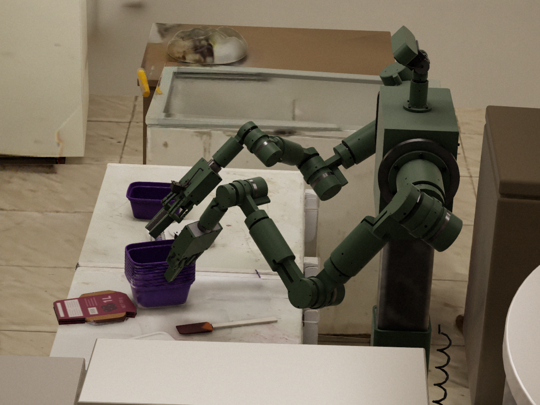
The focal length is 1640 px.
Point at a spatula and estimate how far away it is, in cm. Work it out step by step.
Position in the image: (184, 330)
Endpoints: (177, 330), (277, 320)
Apparent size = √((277 - 177)² + (330 - 320)²) = 100 px
Actual size ≈ 25.4 cm
Depth = focal length · actual size / apparent size = 1640 · 25.4 / 100 = 416.6 cm
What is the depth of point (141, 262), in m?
4.182
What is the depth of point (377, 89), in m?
5.899
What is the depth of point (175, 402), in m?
2.487
